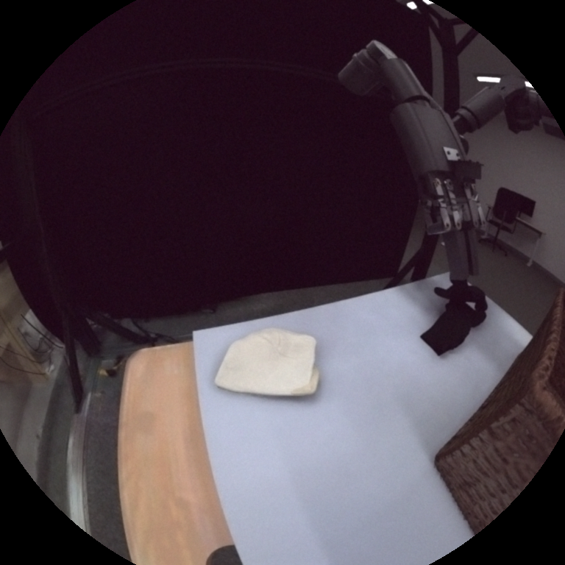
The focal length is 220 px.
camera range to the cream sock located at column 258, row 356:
19.0 centimetres
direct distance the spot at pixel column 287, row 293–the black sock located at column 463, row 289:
116.4 centimetres
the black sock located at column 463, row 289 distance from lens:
21.0 centimetres
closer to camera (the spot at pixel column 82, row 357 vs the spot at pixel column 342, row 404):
the spot at pixel column 342, row 404
